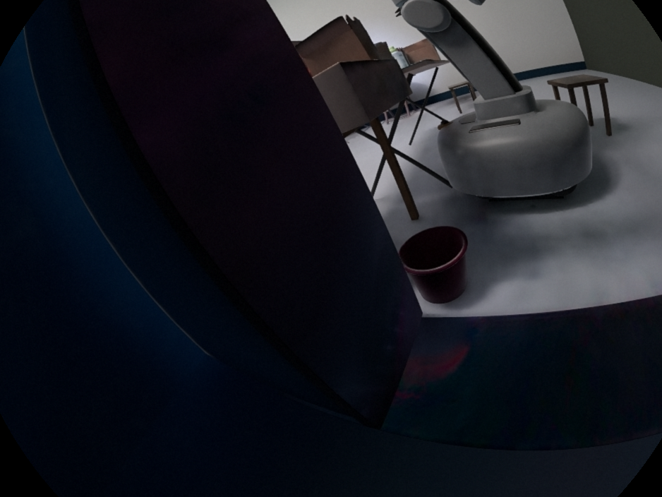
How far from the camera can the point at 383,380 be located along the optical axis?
1.410ft

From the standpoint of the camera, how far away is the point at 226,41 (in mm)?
233

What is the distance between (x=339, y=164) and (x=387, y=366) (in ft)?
1.20

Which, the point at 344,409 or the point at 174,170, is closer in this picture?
the point at 174,170

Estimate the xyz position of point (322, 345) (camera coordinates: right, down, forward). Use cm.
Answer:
(-1.2, 12.4, 31.9)

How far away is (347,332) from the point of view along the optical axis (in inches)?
14.28

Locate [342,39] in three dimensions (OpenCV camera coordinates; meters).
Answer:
(0.031, -0.642, 0.623)

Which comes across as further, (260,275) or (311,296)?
(311,296)

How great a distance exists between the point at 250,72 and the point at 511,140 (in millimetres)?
679

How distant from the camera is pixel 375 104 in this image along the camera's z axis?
47.9cm

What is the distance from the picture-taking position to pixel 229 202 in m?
0.24

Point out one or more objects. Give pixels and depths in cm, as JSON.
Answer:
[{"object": "dark red round container", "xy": [438, 273], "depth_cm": 53.1}]

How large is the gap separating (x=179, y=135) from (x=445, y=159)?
2.723 ft

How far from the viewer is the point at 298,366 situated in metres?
0.31

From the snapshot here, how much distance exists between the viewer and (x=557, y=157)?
19.48 inches

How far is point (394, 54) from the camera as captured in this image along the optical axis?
120.3cm

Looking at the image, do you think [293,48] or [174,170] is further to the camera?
[293,48]

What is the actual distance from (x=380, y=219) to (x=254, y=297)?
0.971 ft
